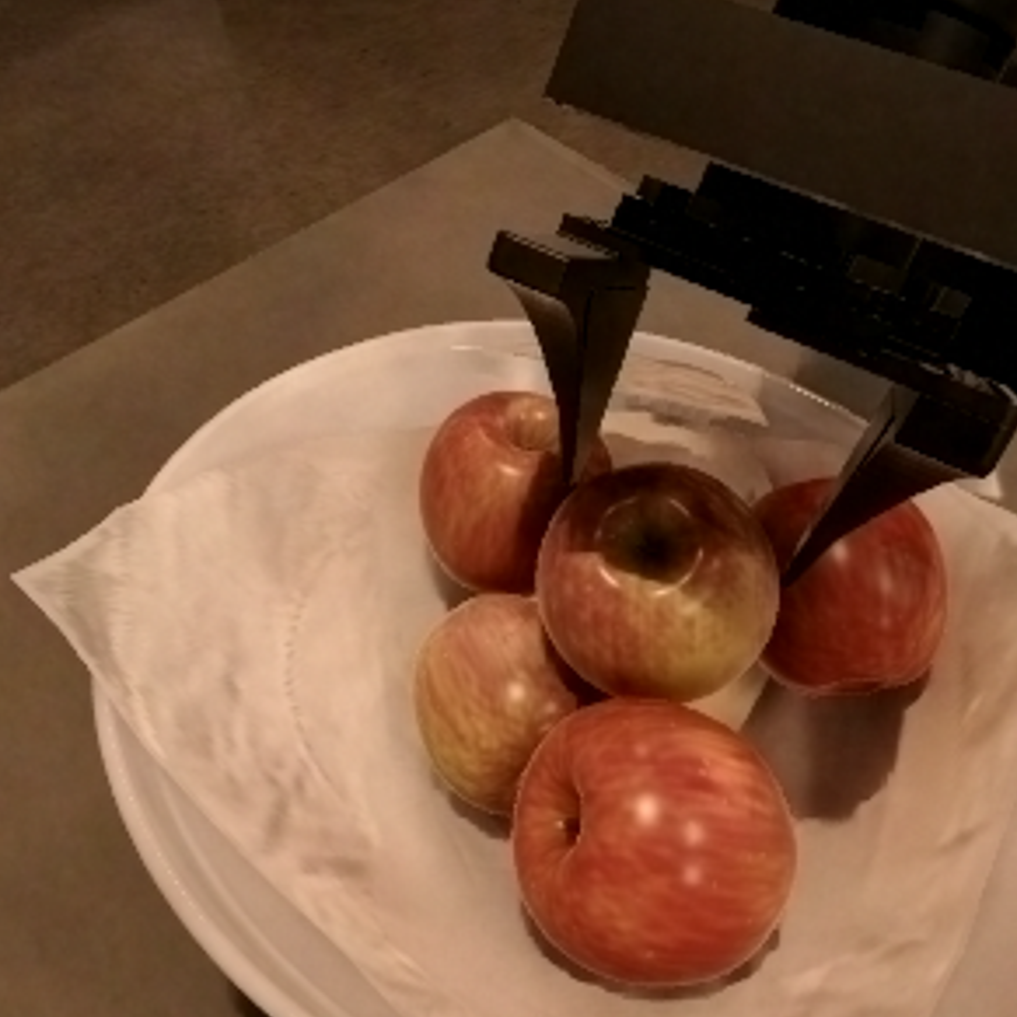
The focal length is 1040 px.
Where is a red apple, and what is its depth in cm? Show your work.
Location: (697, 854)
Edge pixels: (521, 779), (782, 910)
Size in pixels = √((782 − 521)² + (910 − 779)²) = 292 px
True size ≈ 8.4 cm
Distance from the camera = focal length × true size / size in pixels = 1040 × 8.4 / 292 = 29.9 cm
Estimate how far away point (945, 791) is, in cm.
34.8
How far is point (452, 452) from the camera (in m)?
0.38
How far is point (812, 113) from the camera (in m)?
0.18
